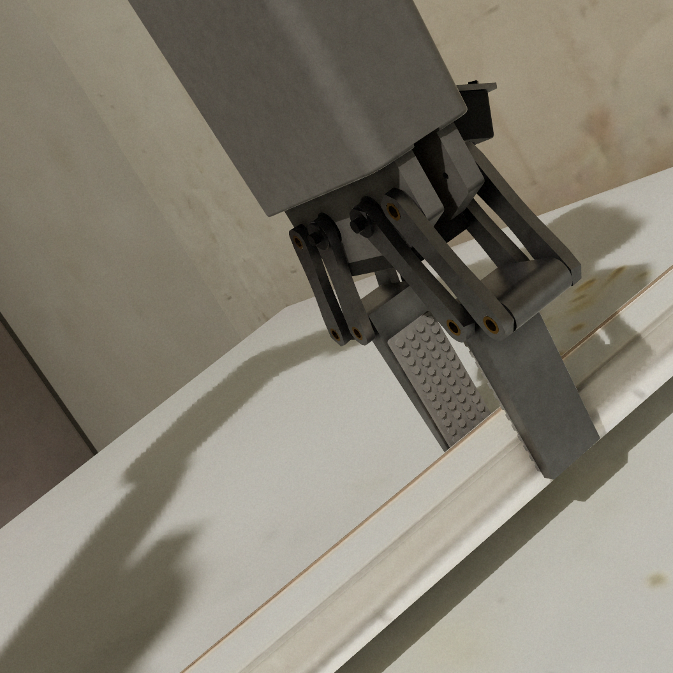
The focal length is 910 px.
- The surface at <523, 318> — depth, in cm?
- The surface at <523, 318> has a depth from the camera of 25.9 centimetres.
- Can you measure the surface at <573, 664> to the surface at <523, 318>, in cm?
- The distance separating the surface at <573, 664> and the surface at <523, 318> is roughly 9.6 centimetres.
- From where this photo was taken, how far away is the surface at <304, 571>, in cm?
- The depth of the surface at <304, 571> is 29.8 centimetres.
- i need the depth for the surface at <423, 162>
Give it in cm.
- From the lens, the surface at <423, 162> is about 28.0 centimetres away.
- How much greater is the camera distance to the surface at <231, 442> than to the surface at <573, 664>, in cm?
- Relative to the surface at <573, 664>, the surface at <231, 442> is further back by 39.4 centimetres.
